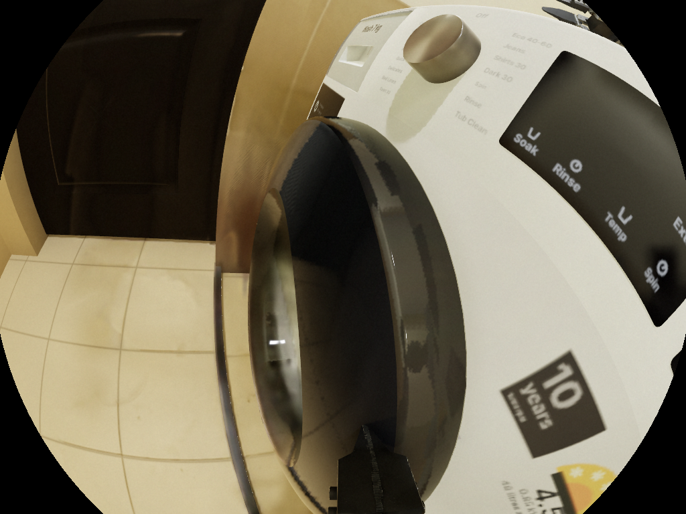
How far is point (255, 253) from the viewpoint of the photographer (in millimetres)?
443

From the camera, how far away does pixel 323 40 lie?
1.219 ft

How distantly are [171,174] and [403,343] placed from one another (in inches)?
30.95

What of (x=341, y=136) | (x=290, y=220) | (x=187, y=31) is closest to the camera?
(x=341, y=136)

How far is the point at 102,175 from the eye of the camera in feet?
1.492

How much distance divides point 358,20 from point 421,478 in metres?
0.682

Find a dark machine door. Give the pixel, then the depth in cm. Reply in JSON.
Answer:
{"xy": [328, 298], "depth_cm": 12.5}

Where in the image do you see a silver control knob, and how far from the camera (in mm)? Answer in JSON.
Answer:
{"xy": [433, 41], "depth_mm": 101}

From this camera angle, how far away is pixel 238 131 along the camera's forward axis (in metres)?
0.477

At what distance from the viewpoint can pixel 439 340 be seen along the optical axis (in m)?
0.090

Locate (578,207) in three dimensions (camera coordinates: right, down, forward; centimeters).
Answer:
(9.6, -2.0, 6.4)

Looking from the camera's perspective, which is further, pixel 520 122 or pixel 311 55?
pixel 311 55

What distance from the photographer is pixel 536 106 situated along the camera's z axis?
0.241 feet

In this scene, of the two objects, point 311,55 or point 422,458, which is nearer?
point 422,458

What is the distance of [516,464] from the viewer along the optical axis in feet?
0.235

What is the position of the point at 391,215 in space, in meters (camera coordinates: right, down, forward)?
(0.022, -0.019, 0.106)

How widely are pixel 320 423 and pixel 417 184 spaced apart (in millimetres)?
152

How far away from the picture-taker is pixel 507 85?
85 mm

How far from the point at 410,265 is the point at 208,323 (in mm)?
706
